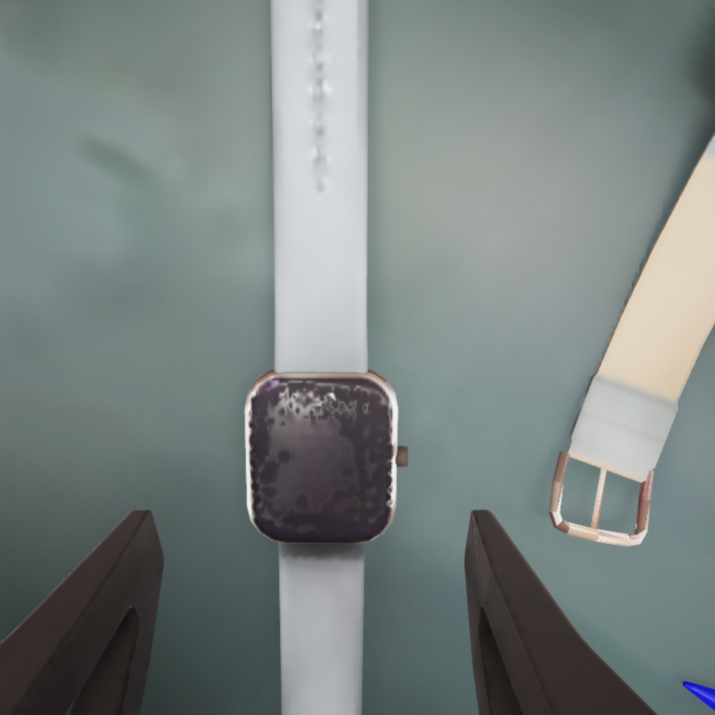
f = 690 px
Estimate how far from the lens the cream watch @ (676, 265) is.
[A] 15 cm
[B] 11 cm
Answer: [A]
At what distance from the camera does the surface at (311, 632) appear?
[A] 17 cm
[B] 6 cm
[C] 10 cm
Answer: [A]
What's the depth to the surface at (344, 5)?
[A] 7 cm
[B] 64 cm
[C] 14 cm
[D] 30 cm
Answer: [C]
